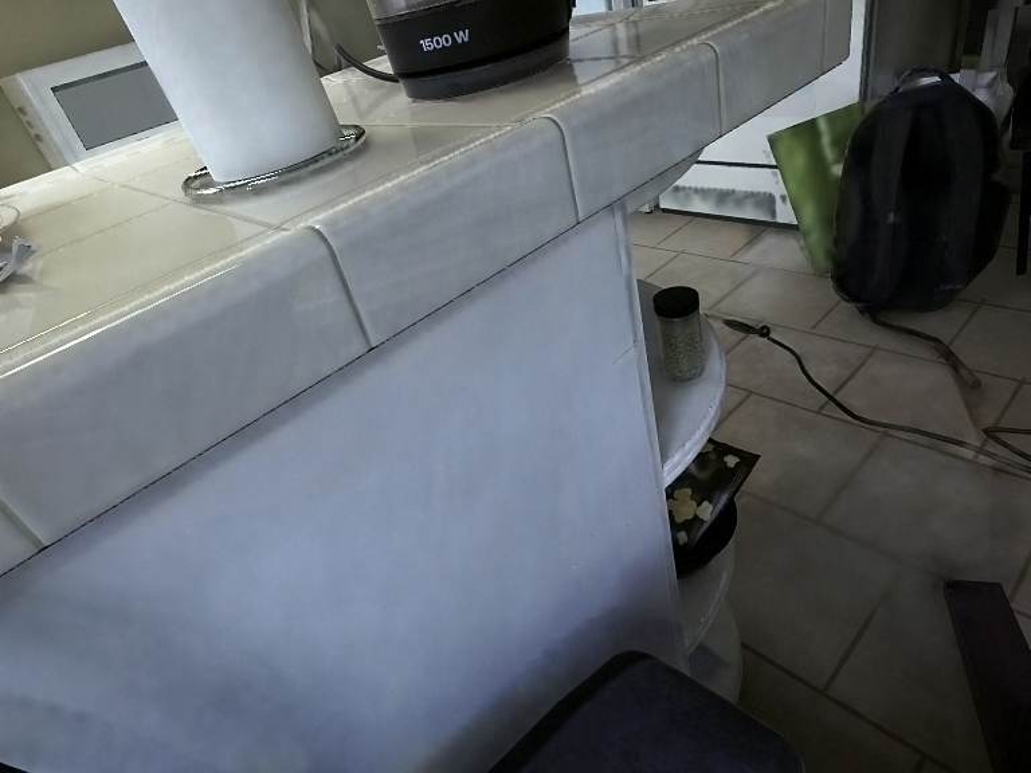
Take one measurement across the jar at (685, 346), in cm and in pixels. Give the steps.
True size ≈ 4.2 cm
Endpoints: (660, 350), (703, 344)
Size in the image = √((703 − 660)² + (350 − 344)²) = 43 px
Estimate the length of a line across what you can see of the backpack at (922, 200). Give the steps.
True size ≈ 60.5 cm
Endpoints: (901, 335), (944, 71)
Size in the image = √((944 − 901)² + (335 − 71)²) = 267 px
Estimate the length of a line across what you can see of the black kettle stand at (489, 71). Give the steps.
True size ≈ 13.8 cm
Endpoints: (405, 95), (570, 49)
Size in the image = √((570 − 405)² + (95 − 49)²) = 171 px
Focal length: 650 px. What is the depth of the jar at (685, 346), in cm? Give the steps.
Distance from the camera = focal length × true size ÷ size in the image = 650 × 4.2 ÷ 43 = 63.5 cm
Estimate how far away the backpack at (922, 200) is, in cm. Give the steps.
Distance from the camera = focal length × true size ÷ size in the image = 650 × 60.5 ÷ 267 = 147.3 cm
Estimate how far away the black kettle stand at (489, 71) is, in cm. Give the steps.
Distance from the camera = focal length × true size ÷ size in the image = 650 × 13.8 ÷ 171 = 52.5 cm
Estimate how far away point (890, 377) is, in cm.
152.1
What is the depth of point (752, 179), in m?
2.261
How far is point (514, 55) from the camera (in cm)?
48.4
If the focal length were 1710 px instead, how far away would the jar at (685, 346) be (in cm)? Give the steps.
Distance from the camera = focal length × true size ÷ size in the image = 1710 × 4.2 ÷ 43 = 167.0 cm
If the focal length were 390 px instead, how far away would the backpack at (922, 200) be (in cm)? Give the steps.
Distance from the camera = focal length × true size ÷ size in the image = 390 × 60.5 ÷ 267 = 88.4 cm
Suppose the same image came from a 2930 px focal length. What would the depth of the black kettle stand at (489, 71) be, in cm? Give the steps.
Distance from the camera = focal length × true size ÷ size in the image = 2930 × 13.8 ÷ 171 = 236.5 cm
